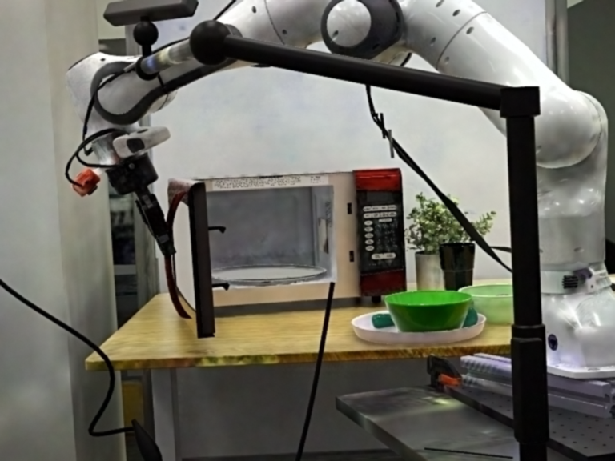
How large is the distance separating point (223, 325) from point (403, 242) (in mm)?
422

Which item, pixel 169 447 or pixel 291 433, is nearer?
pixel 169 447

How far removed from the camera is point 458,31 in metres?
1.495

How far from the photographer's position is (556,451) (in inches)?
49.78

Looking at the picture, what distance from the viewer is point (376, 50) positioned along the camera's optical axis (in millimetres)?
1511

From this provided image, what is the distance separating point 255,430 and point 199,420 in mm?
141

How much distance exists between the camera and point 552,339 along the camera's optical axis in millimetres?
1453

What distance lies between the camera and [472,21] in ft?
4.909

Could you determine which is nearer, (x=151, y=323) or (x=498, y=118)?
(x=498, y=118)

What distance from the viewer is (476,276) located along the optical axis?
8.520 feet

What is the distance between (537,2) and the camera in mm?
2569

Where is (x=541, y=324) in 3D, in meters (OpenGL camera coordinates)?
(0.236, -0.095, -1.051)

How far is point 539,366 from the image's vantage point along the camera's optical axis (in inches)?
40.88

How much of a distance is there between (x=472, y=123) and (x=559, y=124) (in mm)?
1215

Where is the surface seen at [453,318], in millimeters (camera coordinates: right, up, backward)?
(253, -153, -1807)

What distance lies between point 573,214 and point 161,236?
69.9 cm

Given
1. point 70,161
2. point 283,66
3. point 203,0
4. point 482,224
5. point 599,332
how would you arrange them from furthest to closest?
point 203,0 → point 482,224 → point 70,161 → point 599,332 → point 283,66

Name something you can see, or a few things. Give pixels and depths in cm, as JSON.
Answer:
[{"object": "white plate", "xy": [359, 323], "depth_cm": 196.8}, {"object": "glass turntable", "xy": [257, 274], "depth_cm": 233.8}, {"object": "green bowl", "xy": [444, 306], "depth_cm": 178.8}, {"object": "black cup", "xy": [462, 258], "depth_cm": 213.4}]
